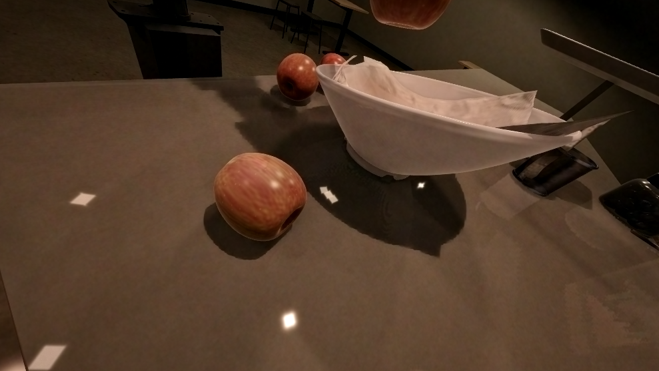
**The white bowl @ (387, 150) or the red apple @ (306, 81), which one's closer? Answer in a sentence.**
From the camera's viewpoint, the closer of the red apple @ (306, 81) and the white bowl @ (387, 150) is the white bowl.

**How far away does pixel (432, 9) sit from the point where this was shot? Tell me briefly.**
Pixel (432, 9) lies at roughly 181 mm from the camera.

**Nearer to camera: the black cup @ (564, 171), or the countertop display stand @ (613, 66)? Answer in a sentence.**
When the black cup @ (564, 171) and the countertop display stand @ (613, 66) are compared by distance to the camera, the closer is the countertop display stand.

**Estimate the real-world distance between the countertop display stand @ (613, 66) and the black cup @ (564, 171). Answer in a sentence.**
Measured point to point, the countertop display stand @ (613, 66) and the black cup @ (564, 171) are 197 mm apart.

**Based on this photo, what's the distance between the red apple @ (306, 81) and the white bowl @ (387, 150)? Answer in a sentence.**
A string stretched from the red apple @ (306, 81) to the white bowl @ (387, 150) would measure 217 mm.

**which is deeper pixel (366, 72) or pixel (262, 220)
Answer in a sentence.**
Comparing pixel (262, 220) and pixel (366, 72), the more distant object is pixel (366, 72).

